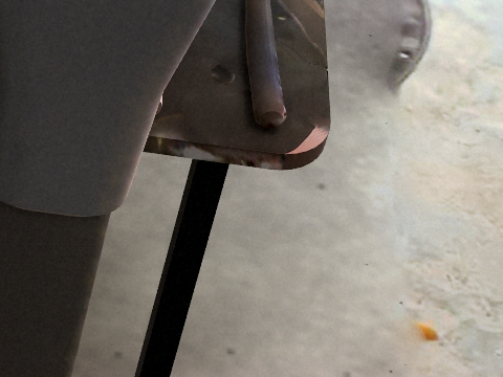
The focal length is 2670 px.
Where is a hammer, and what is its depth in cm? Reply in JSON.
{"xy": [260, 52], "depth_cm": 298.2}
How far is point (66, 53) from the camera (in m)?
2.467
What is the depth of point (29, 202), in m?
2.606
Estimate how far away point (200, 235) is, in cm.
339.3
